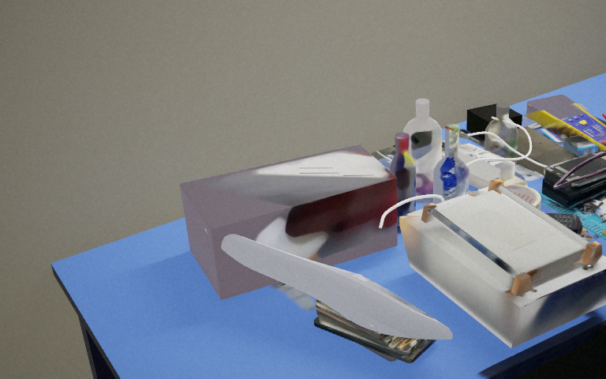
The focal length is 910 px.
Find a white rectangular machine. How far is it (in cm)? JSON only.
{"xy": [522, 262], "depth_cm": 125.2}
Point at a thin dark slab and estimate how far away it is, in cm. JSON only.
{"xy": [372, 346], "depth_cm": 127.2}
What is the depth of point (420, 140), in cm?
157.3
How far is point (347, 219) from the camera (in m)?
1.438
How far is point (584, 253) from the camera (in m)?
1.273
